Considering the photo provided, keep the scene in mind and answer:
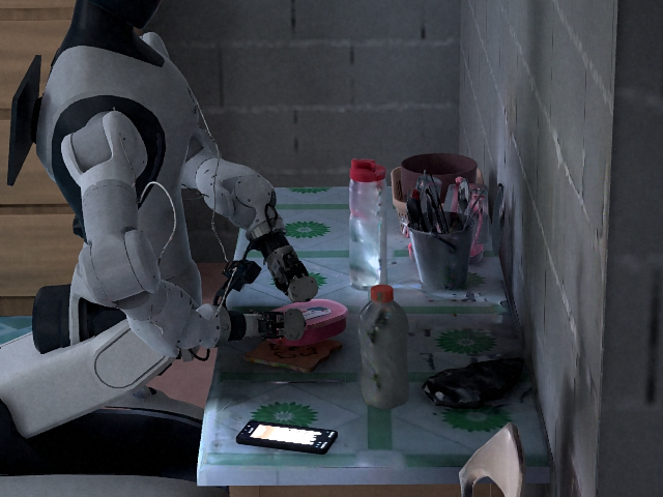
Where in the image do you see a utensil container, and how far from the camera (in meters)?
[439, 269], 3.486 meters

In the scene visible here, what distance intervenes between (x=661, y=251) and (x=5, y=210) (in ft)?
10.184

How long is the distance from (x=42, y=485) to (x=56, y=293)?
0.375 metres

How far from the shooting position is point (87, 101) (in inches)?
118.37

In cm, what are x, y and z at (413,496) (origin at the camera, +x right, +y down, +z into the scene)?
(13.9, 42.0, 285.2)

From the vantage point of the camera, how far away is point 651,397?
223.0cm

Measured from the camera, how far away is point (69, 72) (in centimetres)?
303.6

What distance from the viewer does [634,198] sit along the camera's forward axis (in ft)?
7.010

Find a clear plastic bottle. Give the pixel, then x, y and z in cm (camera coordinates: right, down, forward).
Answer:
[386,371], at (9.6, 21.4, 293.2)

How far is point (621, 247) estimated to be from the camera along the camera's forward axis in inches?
85.02

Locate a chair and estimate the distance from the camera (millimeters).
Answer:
[501,457], 2581 millimeters

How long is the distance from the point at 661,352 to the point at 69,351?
1.431m

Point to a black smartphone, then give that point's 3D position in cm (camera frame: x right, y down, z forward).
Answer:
(289, 440), at (-7.0, 32.3, 283.0)

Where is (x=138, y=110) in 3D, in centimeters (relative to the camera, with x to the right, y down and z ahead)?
(-34.6, -24.8, 302.3)

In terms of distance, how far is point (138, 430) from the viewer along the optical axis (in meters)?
3.577

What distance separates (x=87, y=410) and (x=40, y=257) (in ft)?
5.646

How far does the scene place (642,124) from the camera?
210.4 centimetres

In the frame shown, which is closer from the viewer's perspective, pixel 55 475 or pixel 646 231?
pixel 646 231

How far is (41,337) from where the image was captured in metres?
3.312

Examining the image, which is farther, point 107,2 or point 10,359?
point 10,359

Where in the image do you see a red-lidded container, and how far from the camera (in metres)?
[365, 214], 3.449 metres

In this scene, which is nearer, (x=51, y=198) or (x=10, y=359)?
(x=10, y=359)
